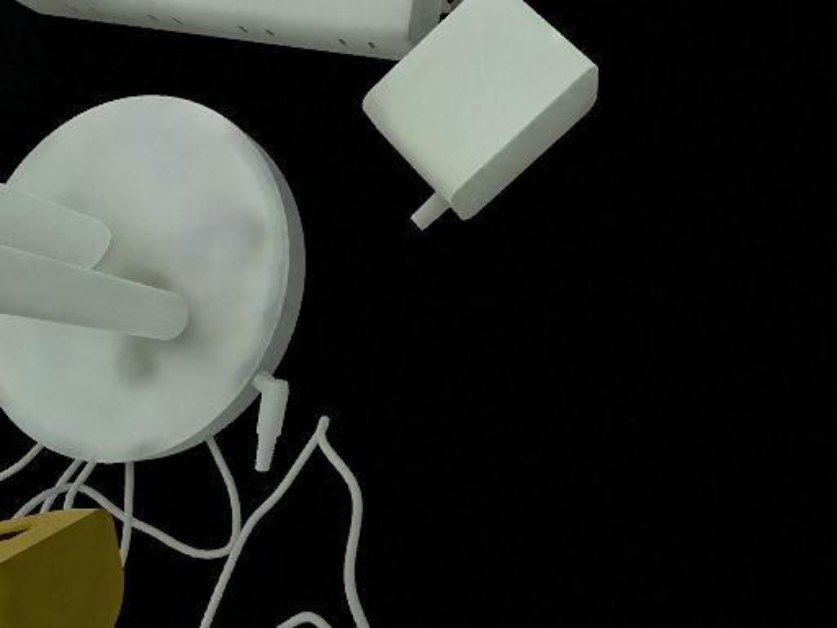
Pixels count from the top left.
Relative to the camera, the white desk lamp located at (134, 295) sits at a depth of 8 in.
In its own frame, the gripper should go toward the surface at (543, 102) by 1 in to the right and 2 in up.
In the photo, the white desk lamp located at (134, 295) is found to the left of the gripper.
For a straight-on approach to the surface at (15, 4), shift the end effector 8 in to the left and 4 in up.
To grasp the surface at (393, 224), the jaws have to slide left.
Distance from the claw tips to the white plug adapter is estimated at 6 in.
Ignoring sideways offset, the surface at (543, 102) is ahead of the fingertips along the tool axis by 6 in.
